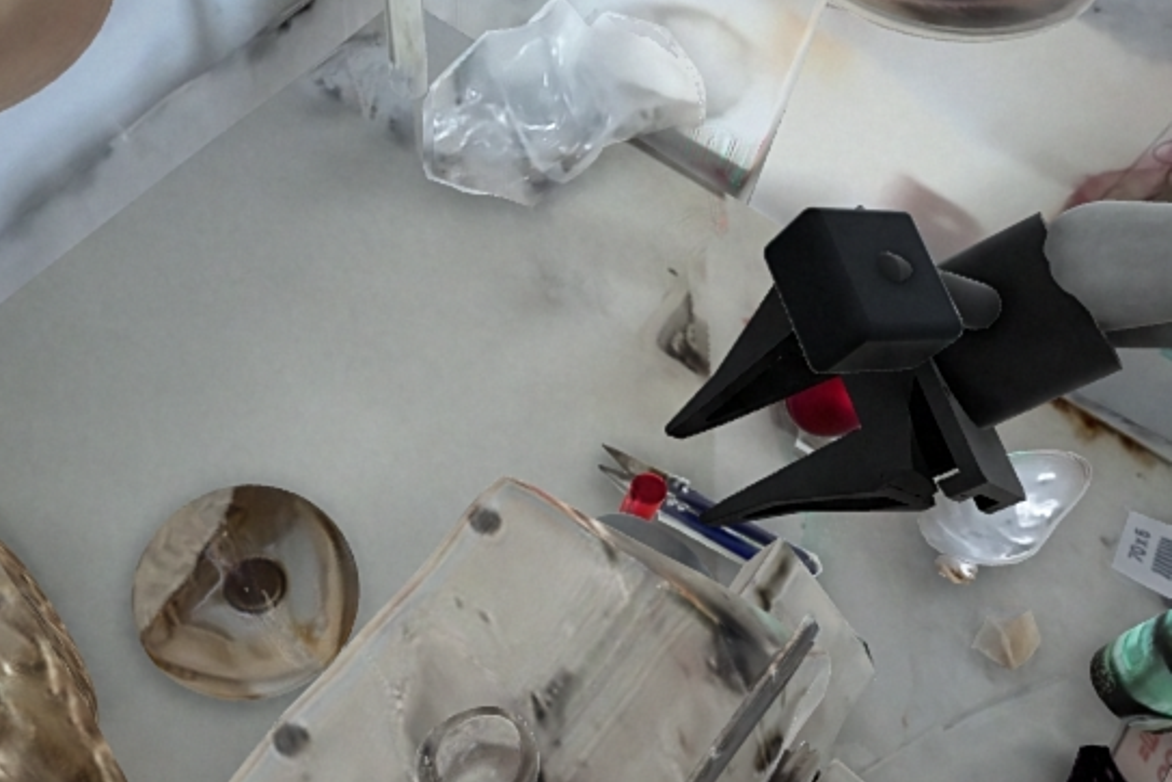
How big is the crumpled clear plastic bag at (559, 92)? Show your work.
Real size ≈ 14.3 cm
Edge pixels: (423, 157), (675, 38)
Size in the image = sqrt((675 - 423)^2 + (157 - 38)^2) = 279 px
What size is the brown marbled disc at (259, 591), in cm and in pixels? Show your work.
Real size ≈ 9.2 cm
Edge pixels: (131, 591), (359, 591)
Size in the image = 359 - 131 = 228 px
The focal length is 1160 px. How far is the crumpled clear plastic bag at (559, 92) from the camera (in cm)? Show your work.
Distance = focal length * real size / size in the image = 1160 * 14.3 / 279 = 59.5 cm
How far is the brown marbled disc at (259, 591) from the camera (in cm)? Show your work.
Distance = focal length * real size / size in the image = 1160 * 9.2 / 228 = 46.8 cm
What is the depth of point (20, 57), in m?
0.34
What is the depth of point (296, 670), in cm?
46.6
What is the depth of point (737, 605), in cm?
29.2
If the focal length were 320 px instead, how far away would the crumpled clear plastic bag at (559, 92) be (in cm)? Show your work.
Distance = focal length * real size / size in the image = 320 * 14.3 / 279 = 16.4 cm
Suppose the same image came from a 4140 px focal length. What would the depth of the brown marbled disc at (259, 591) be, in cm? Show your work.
Distance = focal length * real size / size in the image = 4140 * 9.2 / 228 = 167.1 cm
